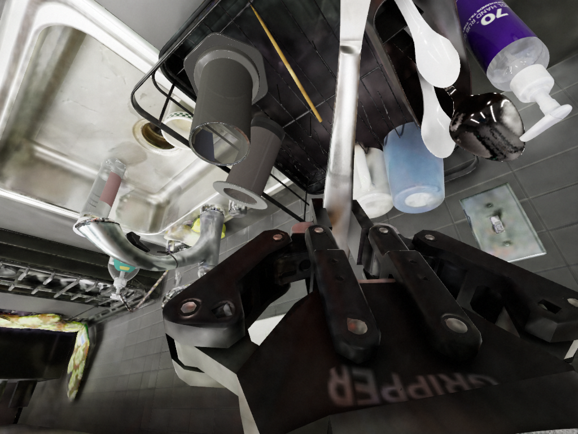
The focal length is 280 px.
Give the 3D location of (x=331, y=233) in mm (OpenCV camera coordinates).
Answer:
(18, 7, 120)

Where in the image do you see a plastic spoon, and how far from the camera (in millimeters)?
(431, 126), 309 millimeters

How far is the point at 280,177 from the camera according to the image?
0.621m

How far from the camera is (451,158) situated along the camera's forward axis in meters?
0.478

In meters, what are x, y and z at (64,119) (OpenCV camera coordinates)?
(-0.491, -0.212, 0.611)

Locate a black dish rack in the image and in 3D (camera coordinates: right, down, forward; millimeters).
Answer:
(160, 123), at (-153, -111, 333)

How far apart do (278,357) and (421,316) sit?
0.040m

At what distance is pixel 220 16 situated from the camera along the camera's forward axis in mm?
328

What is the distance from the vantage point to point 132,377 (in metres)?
0.934

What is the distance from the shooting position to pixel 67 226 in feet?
2.495

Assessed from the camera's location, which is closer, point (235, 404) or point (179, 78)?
point (179, 78)

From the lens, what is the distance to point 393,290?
3.65 inches

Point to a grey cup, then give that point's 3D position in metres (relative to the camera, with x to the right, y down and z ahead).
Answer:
(222,90), at (-0.070, -0.132, 0.294)

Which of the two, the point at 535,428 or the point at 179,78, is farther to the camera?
the point at 179,78

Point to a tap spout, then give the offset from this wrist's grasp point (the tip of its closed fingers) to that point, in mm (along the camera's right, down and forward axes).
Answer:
(211, 229), offset (-209, 32, 498)

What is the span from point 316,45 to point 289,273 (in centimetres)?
35.0

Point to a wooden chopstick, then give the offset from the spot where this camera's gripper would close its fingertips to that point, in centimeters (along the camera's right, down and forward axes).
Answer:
[277, 47], offset (-4.0, -20.8, 17.8)

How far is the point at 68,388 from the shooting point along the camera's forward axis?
119.7 cm

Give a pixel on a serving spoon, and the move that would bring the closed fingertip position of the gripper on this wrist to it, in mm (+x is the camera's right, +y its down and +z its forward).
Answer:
(489, 119), offset (182, -99, 122)

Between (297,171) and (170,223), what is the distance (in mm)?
421

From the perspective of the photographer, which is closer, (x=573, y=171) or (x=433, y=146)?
(x=433, y=146)

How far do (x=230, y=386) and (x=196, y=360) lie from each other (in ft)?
0.042

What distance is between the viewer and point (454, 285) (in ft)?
0.393
